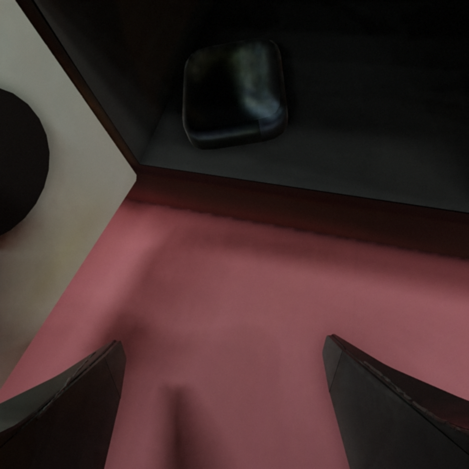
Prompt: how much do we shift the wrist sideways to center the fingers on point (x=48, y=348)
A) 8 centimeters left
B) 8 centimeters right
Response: A

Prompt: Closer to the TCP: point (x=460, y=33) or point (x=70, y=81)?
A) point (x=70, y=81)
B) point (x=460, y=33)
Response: A

